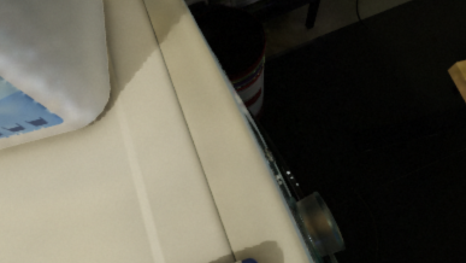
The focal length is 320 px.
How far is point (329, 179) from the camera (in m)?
1.19
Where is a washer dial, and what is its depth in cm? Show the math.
Location: (322, 215)
Edge pixels: (308, 231), (334, 218)
Apparent size = sqrt((334 - 308)**2 + (231 - 218)**2) = 29 px
Real size ~ 2.4 cm
Depth = focal length * real size / apparent size = 320 * 2.4 / 29 = 26.5 cm
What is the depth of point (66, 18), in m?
0.22
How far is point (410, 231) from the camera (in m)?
1.10
